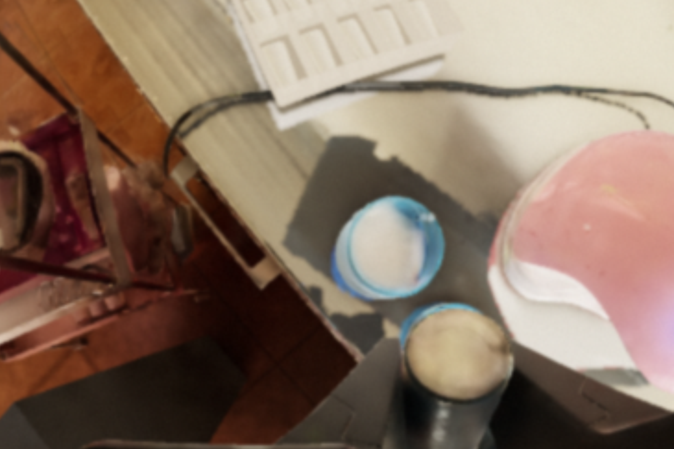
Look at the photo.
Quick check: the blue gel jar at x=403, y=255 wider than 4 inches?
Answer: No.
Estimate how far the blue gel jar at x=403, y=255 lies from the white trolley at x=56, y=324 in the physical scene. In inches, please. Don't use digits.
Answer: Twenty-nine inches.
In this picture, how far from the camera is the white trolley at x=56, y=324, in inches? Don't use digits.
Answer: Twenty-seven inches.
